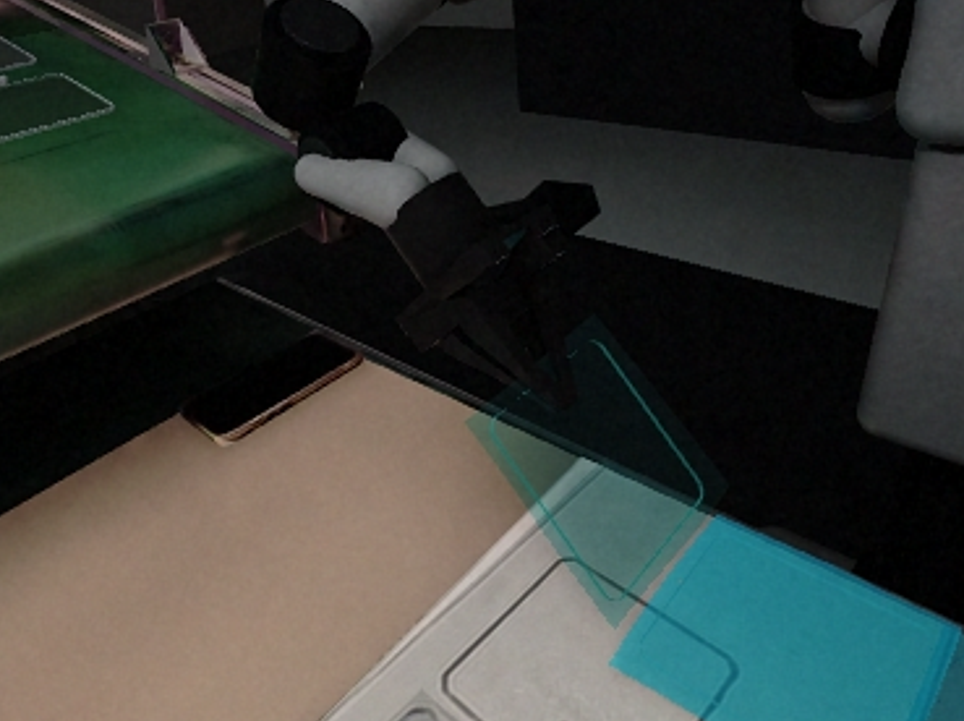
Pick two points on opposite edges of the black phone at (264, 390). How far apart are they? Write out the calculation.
Real size ≈ 15.7 cm
Opposite edges: (197, 428), (349, 344)
Size in the image = √((349 − 197)² + (428 − 344)²) = 174 px
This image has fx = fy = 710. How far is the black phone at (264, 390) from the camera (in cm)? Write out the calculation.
Distance = focal length × real size ÷ size in the image = 710 × 15.7 ÷ 174 = 64.1 cm
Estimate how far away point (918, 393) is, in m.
0.59
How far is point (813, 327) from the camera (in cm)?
192.5
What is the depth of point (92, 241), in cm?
46.1
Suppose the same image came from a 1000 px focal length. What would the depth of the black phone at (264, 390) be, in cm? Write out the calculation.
Distance = focal length × real size ÷ size in the image = 1000 × 15.7 ÷ 174 = 90.2 cm
